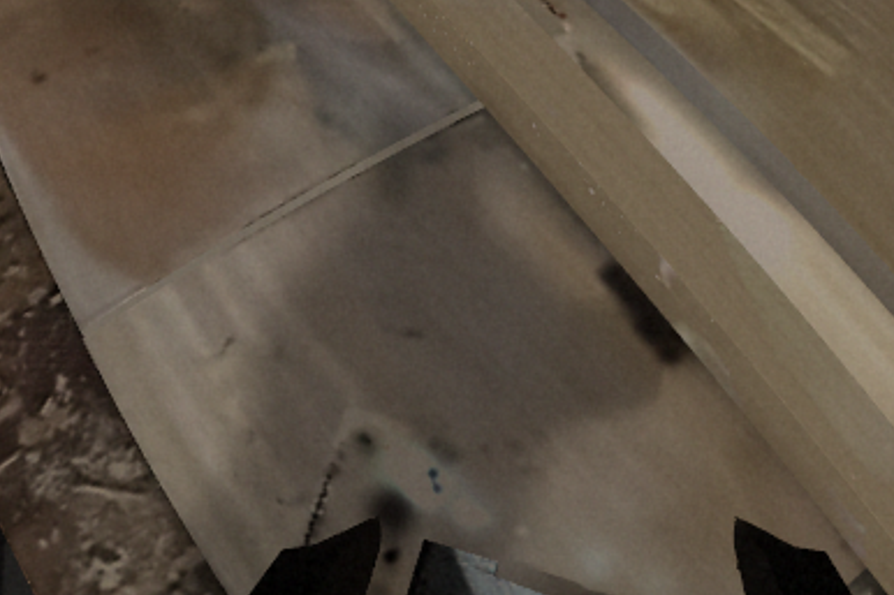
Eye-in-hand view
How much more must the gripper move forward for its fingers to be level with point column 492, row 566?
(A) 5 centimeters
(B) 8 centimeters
B

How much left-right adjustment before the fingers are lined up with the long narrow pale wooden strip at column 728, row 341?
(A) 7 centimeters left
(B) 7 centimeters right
B

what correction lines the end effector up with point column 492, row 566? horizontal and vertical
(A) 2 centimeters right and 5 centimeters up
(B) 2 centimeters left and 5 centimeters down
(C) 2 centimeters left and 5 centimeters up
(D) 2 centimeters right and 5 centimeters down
B

